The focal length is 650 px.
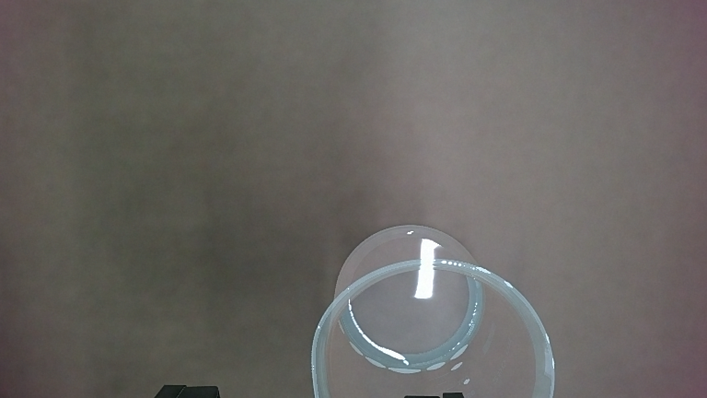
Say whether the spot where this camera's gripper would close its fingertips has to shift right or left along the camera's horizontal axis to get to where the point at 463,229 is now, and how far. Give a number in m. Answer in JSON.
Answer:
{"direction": "right", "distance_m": 0.061}

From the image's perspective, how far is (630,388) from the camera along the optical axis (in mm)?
305

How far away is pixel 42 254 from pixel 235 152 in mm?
103

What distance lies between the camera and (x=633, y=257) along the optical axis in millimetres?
298

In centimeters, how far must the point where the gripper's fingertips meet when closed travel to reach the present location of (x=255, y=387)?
14.7

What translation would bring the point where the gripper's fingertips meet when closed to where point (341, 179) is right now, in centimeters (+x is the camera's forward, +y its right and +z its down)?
(12.7, 0.5, -6.7)

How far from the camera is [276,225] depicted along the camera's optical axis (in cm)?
29.9

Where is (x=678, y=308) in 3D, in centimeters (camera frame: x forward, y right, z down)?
(30.0, 15.1, 5.1)

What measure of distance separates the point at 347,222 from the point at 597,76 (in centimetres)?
13.0

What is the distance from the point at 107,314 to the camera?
1.000 feet

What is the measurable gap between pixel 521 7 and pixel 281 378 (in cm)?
20.3

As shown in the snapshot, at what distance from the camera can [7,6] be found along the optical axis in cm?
29.0

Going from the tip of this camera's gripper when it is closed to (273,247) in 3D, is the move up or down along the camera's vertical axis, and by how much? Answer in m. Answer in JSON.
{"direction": "up", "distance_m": 0.035}

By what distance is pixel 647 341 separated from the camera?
0.302m

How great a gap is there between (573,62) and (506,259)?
9.4 cm

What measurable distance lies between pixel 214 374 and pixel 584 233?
0.185 meters

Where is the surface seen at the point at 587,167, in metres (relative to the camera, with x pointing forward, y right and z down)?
(0.294, 0.106, -0.014)

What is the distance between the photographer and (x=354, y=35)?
0.949ft

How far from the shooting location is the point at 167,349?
12.06 inches

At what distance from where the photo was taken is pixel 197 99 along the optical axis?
293 millimetres

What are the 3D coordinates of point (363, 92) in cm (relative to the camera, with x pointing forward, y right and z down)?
(29.2, 0.4, -4.8)

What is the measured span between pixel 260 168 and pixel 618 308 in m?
0.178
